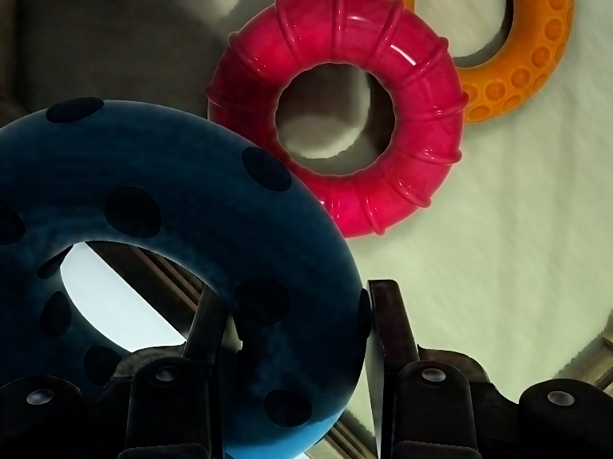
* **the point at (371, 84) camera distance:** 27 centimeters.
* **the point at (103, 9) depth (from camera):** 25 centimeters.
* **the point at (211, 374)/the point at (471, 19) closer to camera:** The point at (211, 374).
